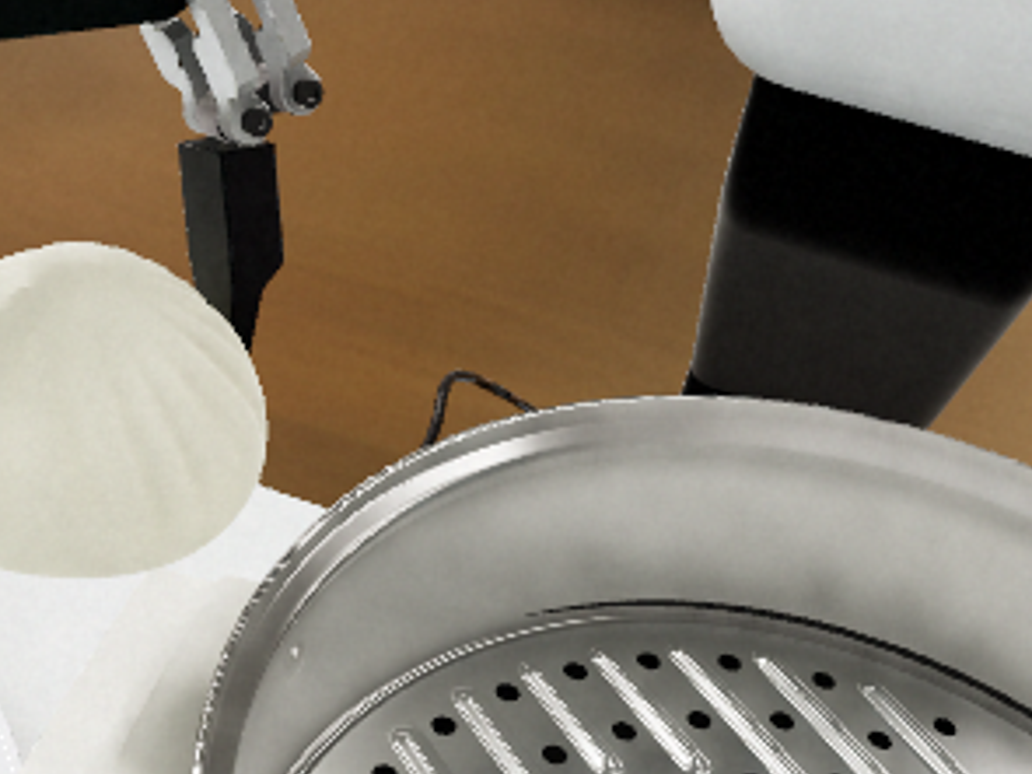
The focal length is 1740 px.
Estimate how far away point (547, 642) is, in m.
0.500
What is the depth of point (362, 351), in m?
2.140
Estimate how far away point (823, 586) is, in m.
0.513
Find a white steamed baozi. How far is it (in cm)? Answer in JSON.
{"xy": [5, 429], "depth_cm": 32.8}
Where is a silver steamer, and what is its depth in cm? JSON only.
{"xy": [362, 604], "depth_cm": 44.5}
